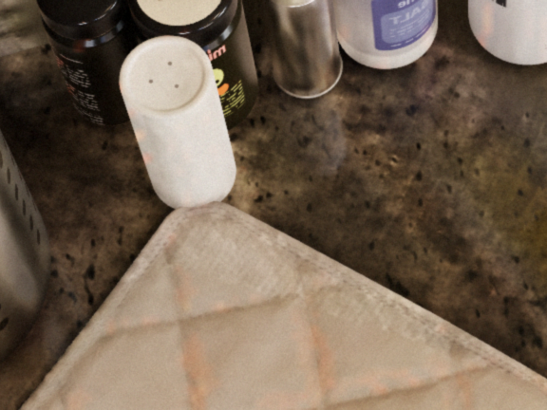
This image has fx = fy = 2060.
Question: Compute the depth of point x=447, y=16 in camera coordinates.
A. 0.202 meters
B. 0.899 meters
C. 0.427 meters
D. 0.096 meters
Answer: B.

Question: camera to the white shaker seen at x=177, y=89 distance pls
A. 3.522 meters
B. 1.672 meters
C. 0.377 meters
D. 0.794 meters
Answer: D.

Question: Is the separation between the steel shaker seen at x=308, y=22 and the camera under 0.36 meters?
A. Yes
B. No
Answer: B.

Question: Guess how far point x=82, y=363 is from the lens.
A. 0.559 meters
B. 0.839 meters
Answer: B.

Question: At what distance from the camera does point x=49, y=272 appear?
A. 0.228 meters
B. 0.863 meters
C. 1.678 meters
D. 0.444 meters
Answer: B.

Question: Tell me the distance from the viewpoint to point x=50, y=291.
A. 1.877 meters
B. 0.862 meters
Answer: B.

